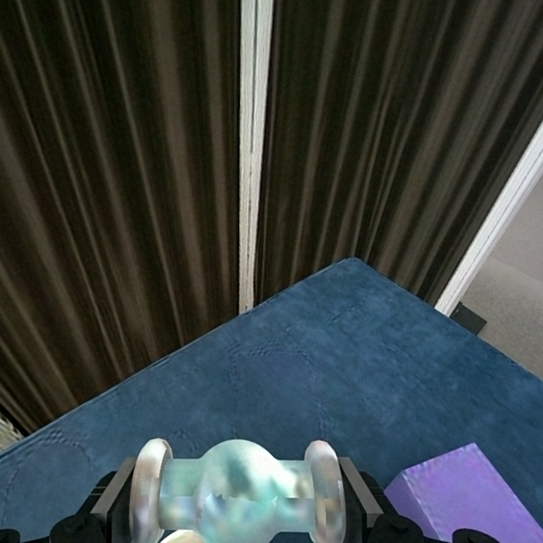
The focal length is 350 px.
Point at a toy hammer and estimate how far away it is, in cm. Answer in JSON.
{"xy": [196, 497], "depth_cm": 11.9}
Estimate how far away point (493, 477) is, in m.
0.260
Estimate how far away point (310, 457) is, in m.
0.130
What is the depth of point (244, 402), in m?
0.375
